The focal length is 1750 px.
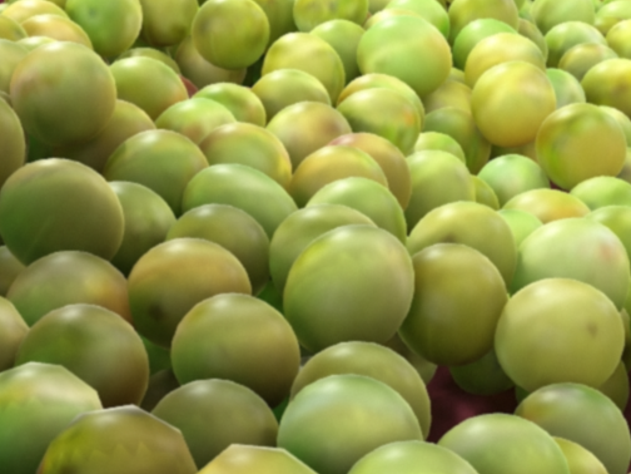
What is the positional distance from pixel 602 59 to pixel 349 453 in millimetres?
492

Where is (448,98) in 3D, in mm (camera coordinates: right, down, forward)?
(55, -57, 726)

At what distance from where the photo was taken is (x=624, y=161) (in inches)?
26.36

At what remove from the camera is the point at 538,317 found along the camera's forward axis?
0.47 m

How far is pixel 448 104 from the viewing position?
0.72 m

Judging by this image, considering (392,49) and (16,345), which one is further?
(392,49)

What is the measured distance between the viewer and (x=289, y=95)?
2.182 feet

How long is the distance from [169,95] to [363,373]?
22.1cm

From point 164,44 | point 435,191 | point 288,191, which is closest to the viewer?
point 288,191

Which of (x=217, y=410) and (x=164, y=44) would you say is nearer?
(x=217, y=410)

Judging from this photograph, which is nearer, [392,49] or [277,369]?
[277,369]

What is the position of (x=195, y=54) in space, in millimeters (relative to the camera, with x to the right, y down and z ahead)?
(-53, -80, 769)

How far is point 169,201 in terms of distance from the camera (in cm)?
54.4

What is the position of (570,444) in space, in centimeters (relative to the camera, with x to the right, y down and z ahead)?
(6.3, 5.1, 43.3)

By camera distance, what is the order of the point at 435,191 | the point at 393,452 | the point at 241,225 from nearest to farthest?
the point at 393,452 → the point at 241,225 → the point at 435,191

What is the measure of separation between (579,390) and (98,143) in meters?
0.19

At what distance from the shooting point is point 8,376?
404 mm

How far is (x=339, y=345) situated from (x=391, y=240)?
4.6 centimetres

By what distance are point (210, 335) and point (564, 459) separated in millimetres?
93

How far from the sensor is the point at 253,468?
364 millimetres

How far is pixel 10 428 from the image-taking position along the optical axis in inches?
15.55

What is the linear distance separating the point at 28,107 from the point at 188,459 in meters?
0.20

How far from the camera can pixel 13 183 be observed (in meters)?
0.48
